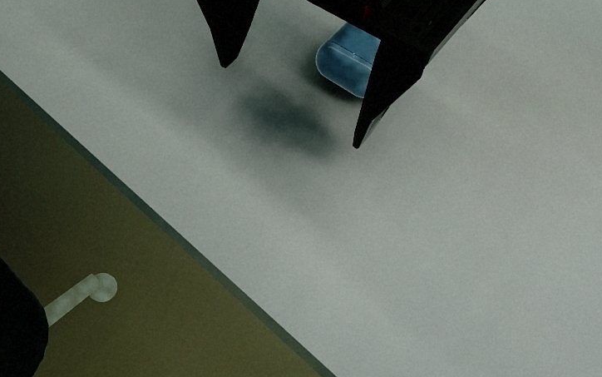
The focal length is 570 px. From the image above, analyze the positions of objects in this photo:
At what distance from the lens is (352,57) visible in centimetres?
32.6

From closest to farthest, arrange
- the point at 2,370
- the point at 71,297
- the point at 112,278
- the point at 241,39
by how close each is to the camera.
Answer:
1. the point at 241,39
2. the point at 2,370
3. the point at 71,297
4. the point at 112,278

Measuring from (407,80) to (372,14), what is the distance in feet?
0.098

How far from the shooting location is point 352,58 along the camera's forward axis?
0.326m

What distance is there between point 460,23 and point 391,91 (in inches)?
1.53

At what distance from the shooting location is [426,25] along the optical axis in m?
0.228

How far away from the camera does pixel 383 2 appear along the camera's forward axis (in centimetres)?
22.6

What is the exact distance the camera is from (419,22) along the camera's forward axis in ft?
0.749

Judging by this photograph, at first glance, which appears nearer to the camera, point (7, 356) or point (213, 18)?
point (213, 18)

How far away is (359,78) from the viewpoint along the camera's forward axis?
1.058ft

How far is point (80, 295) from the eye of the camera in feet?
3.173

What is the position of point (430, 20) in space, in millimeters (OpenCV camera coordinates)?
(52, -67, 229)

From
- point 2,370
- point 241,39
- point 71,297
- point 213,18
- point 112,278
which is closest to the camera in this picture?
point 213,18

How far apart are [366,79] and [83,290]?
2.628ft

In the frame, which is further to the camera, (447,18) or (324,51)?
(324,51)

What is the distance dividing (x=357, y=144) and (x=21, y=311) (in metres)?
0.450

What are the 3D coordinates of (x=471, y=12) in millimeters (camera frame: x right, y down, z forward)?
(71, -74, 241)

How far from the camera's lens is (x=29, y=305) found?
593mm

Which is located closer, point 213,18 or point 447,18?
point 447,18

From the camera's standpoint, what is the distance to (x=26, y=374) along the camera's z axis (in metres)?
0.579

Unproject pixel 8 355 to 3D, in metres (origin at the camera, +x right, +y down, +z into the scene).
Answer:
(-0.286, 0.163, 0.559)

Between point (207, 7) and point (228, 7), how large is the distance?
0.040 ft
